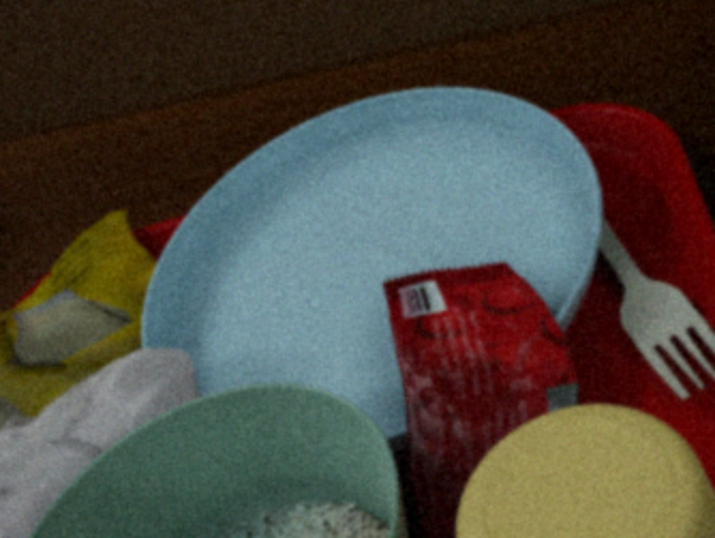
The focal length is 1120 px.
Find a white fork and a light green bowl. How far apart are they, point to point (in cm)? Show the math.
White fork: at (643, 301), depth ≈ 40.4 cm
Light green bowl: at (129, 515), depth ≈ 35.8 cm
Gap across the image ≈ 18.1 cm
Depth gap = 40.4 − 35.8 = 4.6 cm
Total distance = √(gap across the image² + depth gap²) = √(18.1² + 4.6²) = 18.7 cm
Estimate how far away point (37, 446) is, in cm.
38.4
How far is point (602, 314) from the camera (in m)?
0.411
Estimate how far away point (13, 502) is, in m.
0.365
